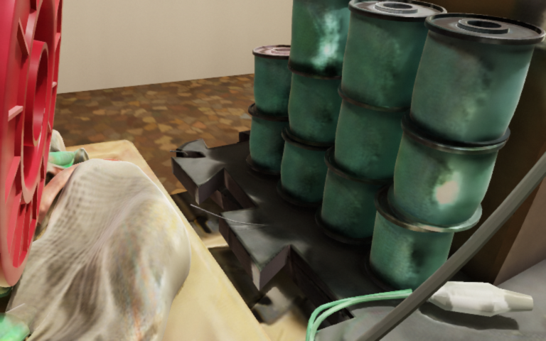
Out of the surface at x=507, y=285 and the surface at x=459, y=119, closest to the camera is the surface at x=459, y=119.
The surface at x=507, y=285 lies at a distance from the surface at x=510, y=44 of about 20 centimetres.
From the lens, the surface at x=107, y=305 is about 22 centimetres away.
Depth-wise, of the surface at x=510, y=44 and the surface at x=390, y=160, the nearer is the surface at x=510, y=44.
